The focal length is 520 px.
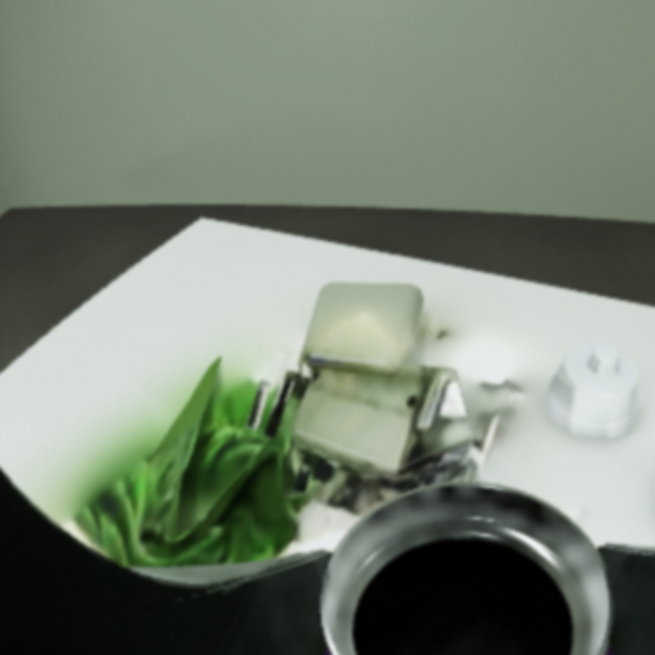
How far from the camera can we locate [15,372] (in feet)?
2.224

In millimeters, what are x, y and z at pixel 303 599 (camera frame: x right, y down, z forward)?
(-6, 49, 87)

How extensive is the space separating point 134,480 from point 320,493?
0.202m

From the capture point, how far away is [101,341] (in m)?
0.721

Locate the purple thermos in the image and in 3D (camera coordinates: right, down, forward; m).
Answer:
(434, 633), at (0.039, 0.132, 0.195)

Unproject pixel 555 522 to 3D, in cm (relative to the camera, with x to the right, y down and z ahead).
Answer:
(5.0, 4.6, 10.6)

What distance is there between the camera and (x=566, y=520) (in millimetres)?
103

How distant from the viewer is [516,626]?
16.7 cm

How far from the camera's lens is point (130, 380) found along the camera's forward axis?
65.1 centimetres

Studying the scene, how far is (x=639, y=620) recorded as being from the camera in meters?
0.073

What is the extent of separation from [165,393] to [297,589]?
0.580 metres

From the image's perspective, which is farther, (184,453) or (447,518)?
(184,453)

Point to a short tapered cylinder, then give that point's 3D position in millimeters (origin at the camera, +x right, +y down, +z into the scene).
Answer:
[593,405], at (267, 85, 478)

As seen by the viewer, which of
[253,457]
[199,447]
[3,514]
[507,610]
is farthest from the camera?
[199,447]

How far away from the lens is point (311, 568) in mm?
93

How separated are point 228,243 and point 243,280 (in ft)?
0.446

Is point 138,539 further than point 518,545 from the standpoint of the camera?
Yes

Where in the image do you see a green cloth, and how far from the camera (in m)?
(247, 528), 0.461 m

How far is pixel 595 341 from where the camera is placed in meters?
0.624

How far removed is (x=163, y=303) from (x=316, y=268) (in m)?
0.247
